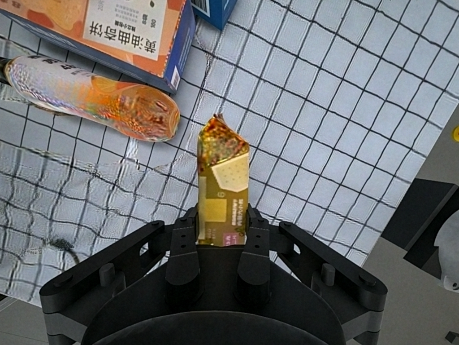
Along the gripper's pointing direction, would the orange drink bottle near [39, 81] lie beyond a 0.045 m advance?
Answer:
Nope.
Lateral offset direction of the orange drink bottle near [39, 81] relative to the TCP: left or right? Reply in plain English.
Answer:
To bring the tool in line with the orange drink bottle near [39, 81], nudge it left.
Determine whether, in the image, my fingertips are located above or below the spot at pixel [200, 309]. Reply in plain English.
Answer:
The fingertips appear above the spot at pixel [200, 309] in the image.
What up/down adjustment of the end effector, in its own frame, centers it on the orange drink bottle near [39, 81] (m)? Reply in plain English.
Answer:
In the wrist view, the vertical jog that puts the tool tip in line with the orange drink bottle near [39, 81] is 0.135 m up.
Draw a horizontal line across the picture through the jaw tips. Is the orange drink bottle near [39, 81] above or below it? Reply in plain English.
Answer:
In the picture, the orange drink bottle near [39, 81] is above the jaw tips.
